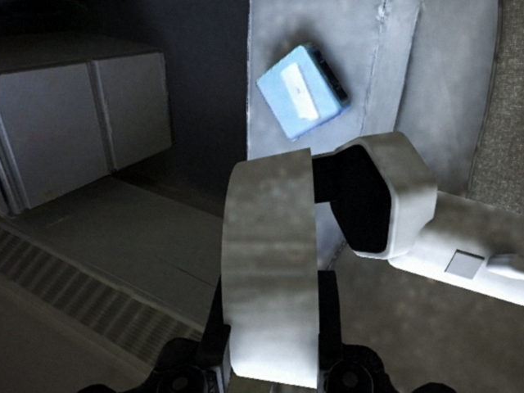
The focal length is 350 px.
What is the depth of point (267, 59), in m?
0.623
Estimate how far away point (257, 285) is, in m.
0.102
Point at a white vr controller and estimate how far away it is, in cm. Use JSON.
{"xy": [474, 255], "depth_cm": 12.6}
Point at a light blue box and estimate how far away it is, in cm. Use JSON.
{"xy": [296, 102], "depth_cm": 58.3}
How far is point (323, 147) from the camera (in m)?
0.645
